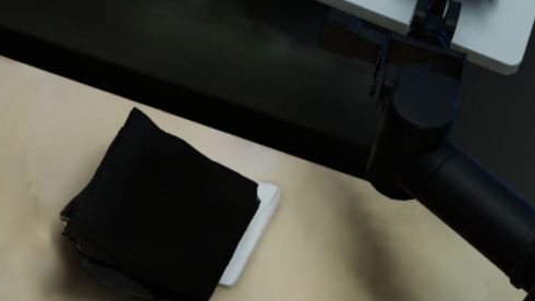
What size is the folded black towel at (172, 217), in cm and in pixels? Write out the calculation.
Real size ≈ 17.1 cm
Edges: (99, 175), (228, 249)
Size in pixels = √((228 - 99)² + (249 - 175)²) = 149 px
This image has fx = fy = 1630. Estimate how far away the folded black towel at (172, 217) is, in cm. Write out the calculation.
Distance from the camera = focal length × real size / size in pixels = 1630 × 17.1 / 149 = 187.1 cm
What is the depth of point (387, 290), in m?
1.97
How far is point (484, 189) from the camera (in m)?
1.74
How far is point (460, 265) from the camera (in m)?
2.00
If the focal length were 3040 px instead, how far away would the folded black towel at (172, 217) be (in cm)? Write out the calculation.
Distance from the camera = focal length × real size / size in pixels = 3040 × 17.1 / 149 = 348.9 cm
